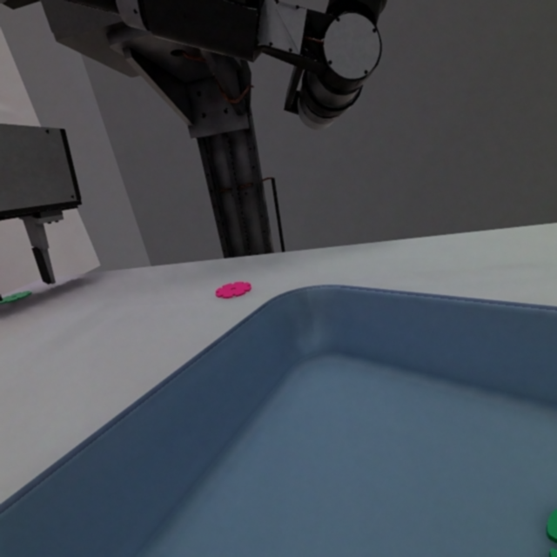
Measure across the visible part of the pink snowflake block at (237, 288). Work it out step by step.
Real size ≈ 3.3 cm
Edges: (215, 293), (251, 286)
Size in pixels = √((251 - 215)² + (293 - 286)²) = 37 px
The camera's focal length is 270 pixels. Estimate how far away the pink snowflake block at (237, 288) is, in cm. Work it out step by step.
Depth = focal length · real size / size in pixels = 270 · 3.3 / 37 = 24.1 cm
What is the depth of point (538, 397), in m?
0.10
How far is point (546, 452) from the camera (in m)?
0.08
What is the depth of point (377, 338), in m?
0.13
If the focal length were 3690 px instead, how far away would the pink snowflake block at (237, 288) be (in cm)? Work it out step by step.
Depth = focal length · real size / size in pixels = 3690 · 3.3 / 37 = 329.1 cm
